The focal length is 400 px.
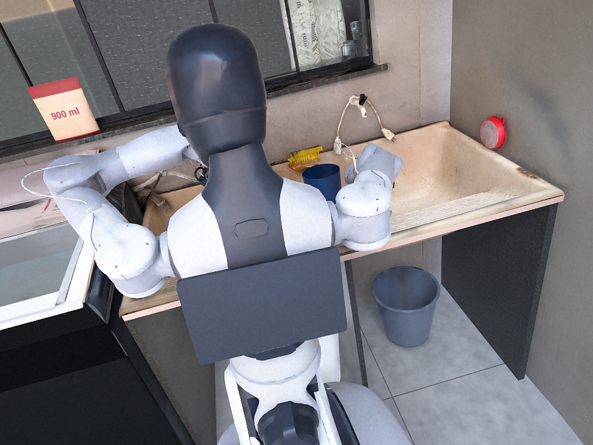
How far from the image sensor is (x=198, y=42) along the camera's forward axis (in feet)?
1.92

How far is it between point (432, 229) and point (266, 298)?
0.60 m

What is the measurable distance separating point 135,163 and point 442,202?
118.7 centimetres

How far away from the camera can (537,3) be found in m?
1.06

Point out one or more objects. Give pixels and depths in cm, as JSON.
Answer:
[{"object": "cream pouch", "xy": [64, 123], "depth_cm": 135.5}, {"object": "blue-grey bucket", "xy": [400, 314], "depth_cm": 167.5}]

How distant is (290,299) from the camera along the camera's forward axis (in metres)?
0.68

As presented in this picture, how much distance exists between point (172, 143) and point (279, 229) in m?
0.43

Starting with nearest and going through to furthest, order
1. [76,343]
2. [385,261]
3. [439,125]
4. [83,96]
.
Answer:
[76,343] < [83,96] < [439,125] < [385,261]

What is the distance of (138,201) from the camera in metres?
1.55

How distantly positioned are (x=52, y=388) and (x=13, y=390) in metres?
0.09

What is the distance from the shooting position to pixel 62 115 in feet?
4.41

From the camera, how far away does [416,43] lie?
57.17 inches

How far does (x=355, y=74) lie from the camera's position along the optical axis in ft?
4.74

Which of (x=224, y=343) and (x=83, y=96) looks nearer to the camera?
(x=224, y=343)

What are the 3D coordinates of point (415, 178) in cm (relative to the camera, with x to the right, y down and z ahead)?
(50.5, -18.8, 168.8)

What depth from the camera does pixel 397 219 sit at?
4.228ft

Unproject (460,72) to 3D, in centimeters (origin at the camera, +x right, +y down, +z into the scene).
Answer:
(60.8, -55.7, 147.5)

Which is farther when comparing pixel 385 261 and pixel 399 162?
pixel 385 261
